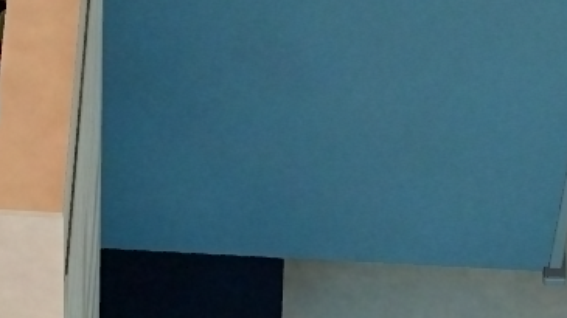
Question: Under 9 metres from the camera, pixel (x=345, y=264)?
(A) Yes (B) No
Answer: A

Question: Under 9 metres from the camera, pixel (x=84, y=78)?
(A) Yes (B) No
Answer: A

Question: Under 2 metres from the camera, pixel (x=50, y=235)?
(A) Yes (B) No
Answer: B

Question: Under 2 metres from the camera, pixel (x=364, y=298)?
(A) No (B) Yes
Answer: A

